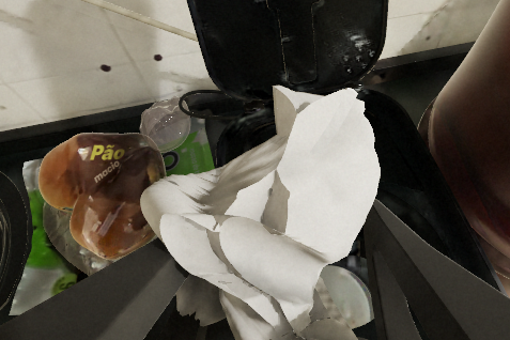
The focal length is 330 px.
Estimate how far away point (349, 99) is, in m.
0.09
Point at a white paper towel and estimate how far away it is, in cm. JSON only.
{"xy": [249, 235], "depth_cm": 6.7}
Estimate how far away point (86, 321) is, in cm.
4.9
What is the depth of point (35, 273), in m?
0.39
